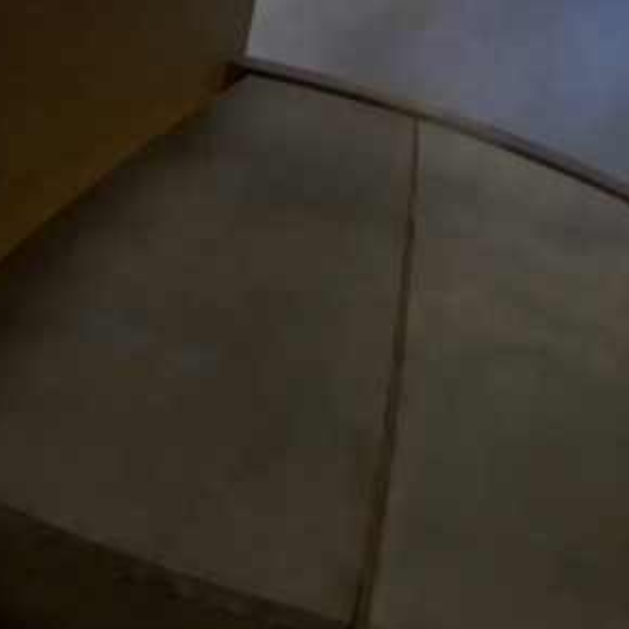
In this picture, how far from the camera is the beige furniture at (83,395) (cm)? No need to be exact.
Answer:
Roughly 13 cm.
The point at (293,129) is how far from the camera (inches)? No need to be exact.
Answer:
Roughly 13 in.
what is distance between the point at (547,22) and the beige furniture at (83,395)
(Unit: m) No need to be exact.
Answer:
Roughly 0.79 m.
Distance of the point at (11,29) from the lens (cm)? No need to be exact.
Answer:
Roughly 16 cm.
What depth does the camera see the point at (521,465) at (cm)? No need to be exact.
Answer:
Roughly 15 cm.
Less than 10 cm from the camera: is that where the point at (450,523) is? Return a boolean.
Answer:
False
